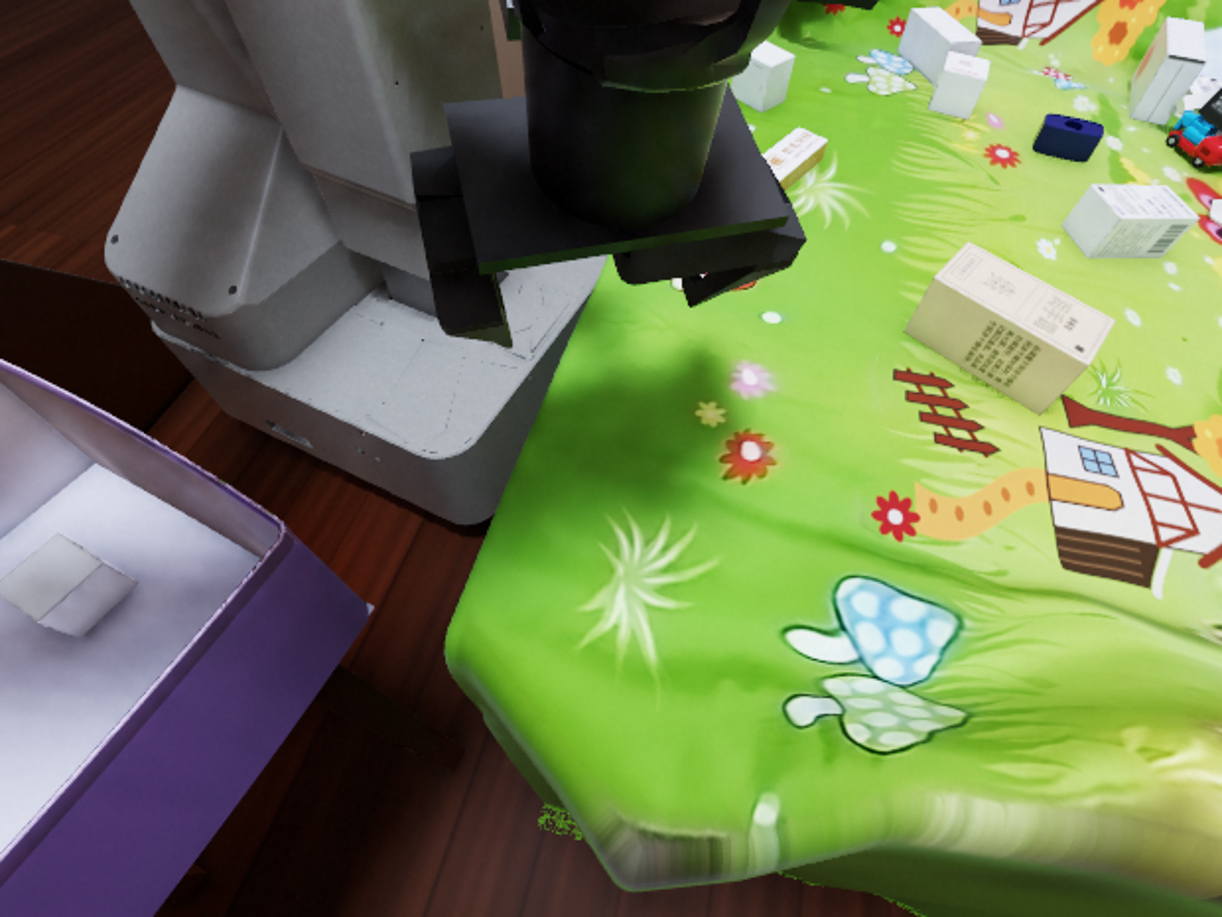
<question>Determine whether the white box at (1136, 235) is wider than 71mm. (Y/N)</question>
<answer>N</answer>
